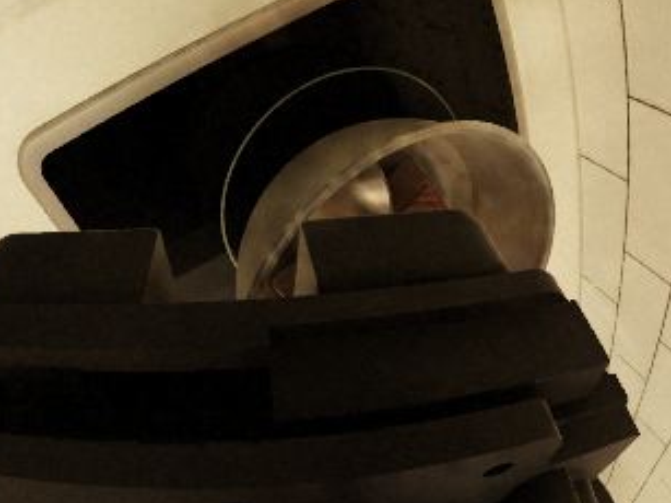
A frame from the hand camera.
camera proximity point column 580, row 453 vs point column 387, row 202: Point column 580, row 453.
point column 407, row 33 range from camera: 0.173 m.
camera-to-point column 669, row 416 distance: 0.285 m.
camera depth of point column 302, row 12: 0.153 m.
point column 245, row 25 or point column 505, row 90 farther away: Point column 505, row 90.
